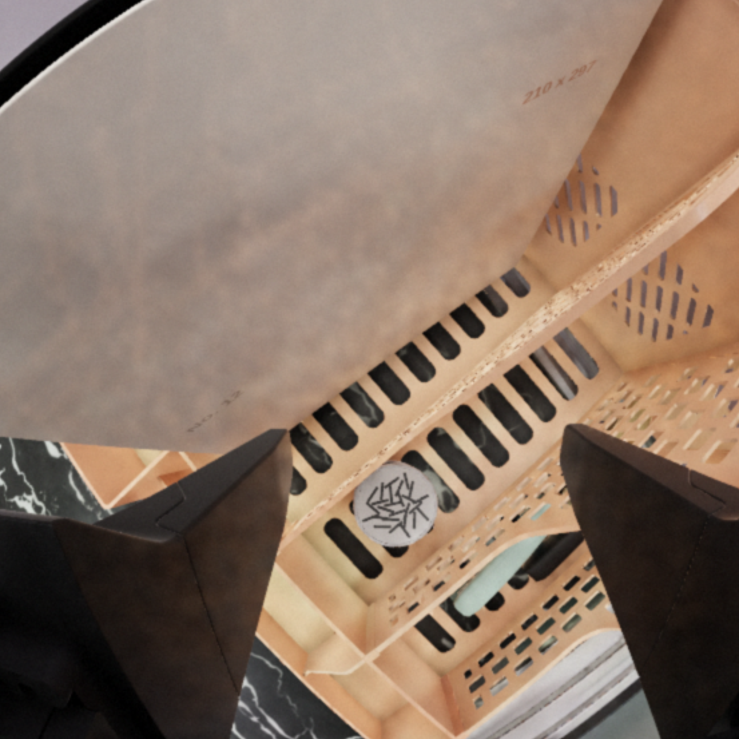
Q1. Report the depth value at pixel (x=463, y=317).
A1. 36.5 cm

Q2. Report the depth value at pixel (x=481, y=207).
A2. 20.4 cm

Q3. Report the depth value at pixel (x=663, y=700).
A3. 6.2 cm

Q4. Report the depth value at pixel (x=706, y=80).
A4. 13.5 cm

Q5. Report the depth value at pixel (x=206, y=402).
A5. 19.6 cm

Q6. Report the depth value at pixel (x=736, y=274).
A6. 18.8 cm

